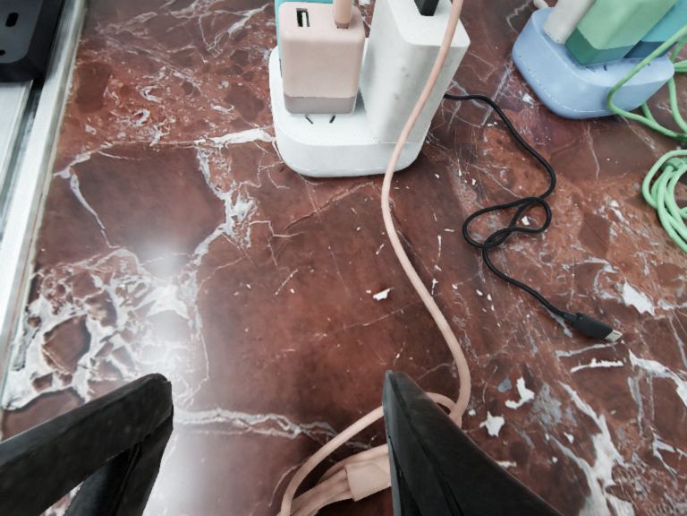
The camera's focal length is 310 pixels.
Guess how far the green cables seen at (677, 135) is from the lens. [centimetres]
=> 24.9
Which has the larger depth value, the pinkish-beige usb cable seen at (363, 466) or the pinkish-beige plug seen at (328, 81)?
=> pinkish-beige plug
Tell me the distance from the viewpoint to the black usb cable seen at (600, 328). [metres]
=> 0.169
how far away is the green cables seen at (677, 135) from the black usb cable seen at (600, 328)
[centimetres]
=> 20.2
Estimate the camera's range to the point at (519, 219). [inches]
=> 8.1
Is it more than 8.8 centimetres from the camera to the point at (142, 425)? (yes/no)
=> no
